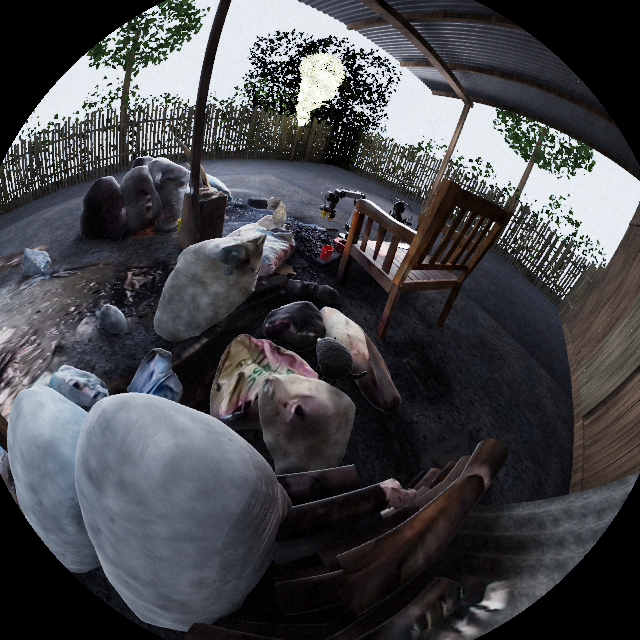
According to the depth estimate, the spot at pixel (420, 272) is 134 cm from the camera.
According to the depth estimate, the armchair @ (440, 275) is 138 cm from the camera.
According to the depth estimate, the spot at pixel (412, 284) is 122 cm from the camera.
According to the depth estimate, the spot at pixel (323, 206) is 179 cm from the camera.
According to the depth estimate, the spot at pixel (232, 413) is 73 cm from the camera.
